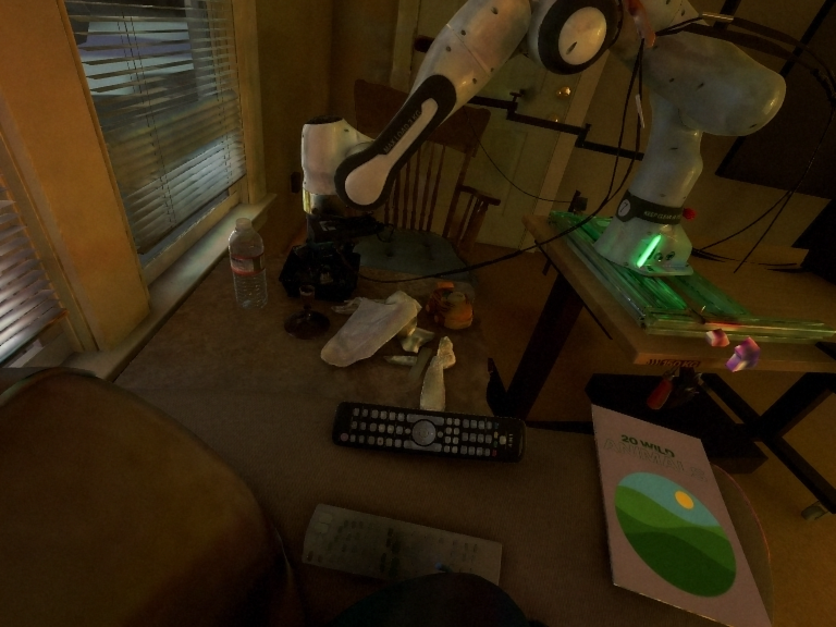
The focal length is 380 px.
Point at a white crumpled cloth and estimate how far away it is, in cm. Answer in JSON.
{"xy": [351, 347], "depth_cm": 74.9}
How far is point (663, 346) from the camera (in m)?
0.69
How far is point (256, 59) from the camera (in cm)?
113.8
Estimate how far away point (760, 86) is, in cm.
59.7
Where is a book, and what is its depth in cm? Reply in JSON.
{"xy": [639, 478], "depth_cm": 46.9}
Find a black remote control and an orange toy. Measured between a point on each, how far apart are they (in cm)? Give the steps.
Black remote control: at (486, 433), depth: about 42.3 cm
Orange toy: at (457, 305), depth: about 86.5 cm
Offset across the image: about 15.2 cm
Depth offset = 86.5 - 42.3 = 44.2 cm
Distance = sqrt(offset across the image^2 + depth offset^2) = sqrt(15.2^2 + 44.2^2) = 46.7 cm
